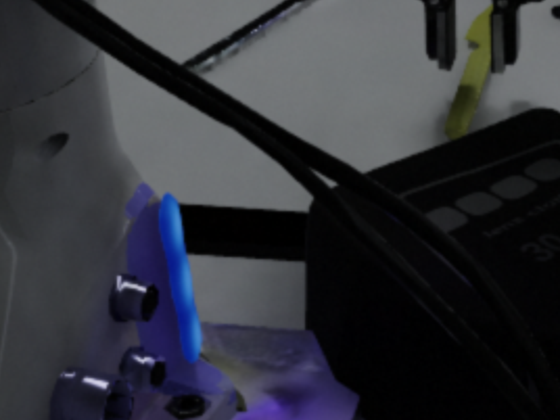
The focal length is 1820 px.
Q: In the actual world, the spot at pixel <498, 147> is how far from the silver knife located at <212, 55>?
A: Roughly 13.2 inches.
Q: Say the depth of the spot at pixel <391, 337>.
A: Roughly 27.1 inches.
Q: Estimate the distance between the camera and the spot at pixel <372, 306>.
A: Roughly 27.3 inches.
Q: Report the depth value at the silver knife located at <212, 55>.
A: Roughly 41.9 inches.
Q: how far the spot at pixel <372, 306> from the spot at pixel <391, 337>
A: Roughly 0.6 inches.
